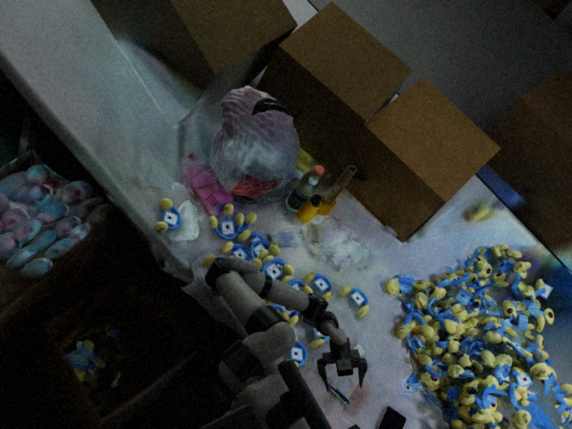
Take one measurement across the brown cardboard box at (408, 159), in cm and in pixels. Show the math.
True size ≈ 48.7 cm
Endpoints: (363, 205), (459, 109)
Size in the image = √((459 - 363)² + (205 - 109)²) = 136 px
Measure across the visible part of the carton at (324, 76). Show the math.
True size ≈ 39.4 cm
Endpoints: (285, 39), (368, 119)
Size in the image = √((368 - 285)² + (119 - 39)²) = 115 px
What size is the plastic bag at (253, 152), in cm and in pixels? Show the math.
True size ≈ 36.3 cm
Endpoints: (243, 199), (267, 93)
Size in the image = √((267 - 243)² + (199 - 93)²) = 109 px
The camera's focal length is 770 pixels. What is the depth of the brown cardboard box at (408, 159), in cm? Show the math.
Distance = focal length · true size / size in the image = 770 · 48.7 / 136 = 275.7 cm
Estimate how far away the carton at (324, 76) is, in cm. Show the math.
Distance = focal length · true size / size in the image = 770 · 39.4 / 115 = 263.8 cm
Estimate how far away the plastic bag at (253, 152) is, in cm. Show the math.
Distance = focal length · true size / size in the image = 770 · 36.3 / 109 = 256.4 cm
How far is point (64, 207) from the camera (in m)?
2.53
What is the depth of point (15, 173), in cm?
268.6
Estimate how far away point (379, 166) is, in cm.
262.5
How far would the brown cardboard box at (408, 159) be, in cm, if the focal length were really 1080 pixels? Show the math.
Distance = focal length · true size / size in the image = 1080 · 48.7 / 136 = 386.7 cm
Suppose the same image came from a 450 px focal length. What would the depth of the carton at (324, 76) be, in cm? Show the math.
Distance = focal length · true size / size in the image = 450 · 39.4 / 115 = 154.2 cm
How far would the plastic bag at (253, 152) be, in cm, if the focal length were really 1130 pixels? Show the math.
Distance = focal length · true size / size in the image = 1130 · 36.3 / 109 = 376.3 cm
